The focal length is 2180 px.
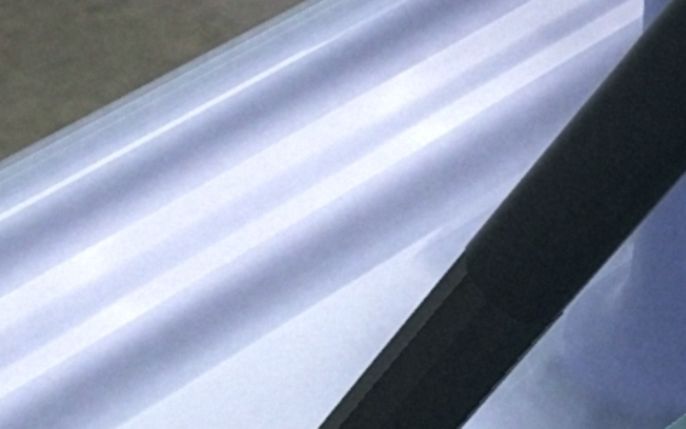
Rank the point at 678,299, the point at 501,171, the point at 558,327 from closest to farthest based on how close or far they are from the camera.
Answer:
the point at 678,299 < the point at 558,327 < the point at 501,171

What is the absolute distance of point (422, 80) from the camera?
549mm

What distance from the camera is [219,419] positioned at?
1.562 ft

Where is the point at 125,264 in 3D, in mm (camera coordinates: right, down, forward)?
(-50, 12, 502)

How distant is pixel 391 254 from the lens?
0.516 metres

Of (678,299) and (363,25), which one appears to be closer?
(678,299)

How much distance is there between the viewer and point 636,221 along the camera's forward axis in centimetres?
28.2

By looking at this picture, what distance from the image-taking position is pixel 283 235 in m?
0.517

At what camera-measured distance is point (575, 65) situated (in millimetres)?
566

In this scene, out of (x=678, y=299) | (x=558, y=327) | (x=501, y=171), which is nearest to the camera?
(x=678, y=299)

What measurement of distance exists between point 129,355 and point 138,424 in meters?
0.020

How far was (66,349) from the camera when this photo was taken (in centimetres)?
48.8

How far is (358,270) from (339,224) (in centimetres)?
1.5

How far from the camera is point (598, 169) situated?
27.7 cm

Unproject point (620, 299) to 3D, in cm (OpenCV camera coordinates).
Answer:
(5.8, 1.8, 45.3)

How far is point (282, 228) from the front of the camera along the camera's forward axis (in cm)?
51.8

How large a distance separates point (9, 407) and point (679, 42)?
248 millimetres

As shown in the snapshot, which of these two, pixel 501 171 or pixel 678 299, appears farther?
pixel 501 171

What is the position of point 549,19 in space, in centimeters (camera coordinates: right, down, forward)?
(5.4, -5.1, 57.0)

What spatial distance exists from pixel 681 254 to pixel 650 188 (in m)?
0.140

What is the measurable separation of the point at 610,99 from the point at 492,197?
256mm

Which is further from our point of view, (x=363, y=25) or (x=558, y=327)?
(x=363, y=25)

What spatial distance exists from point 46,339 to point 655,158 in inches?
9.48
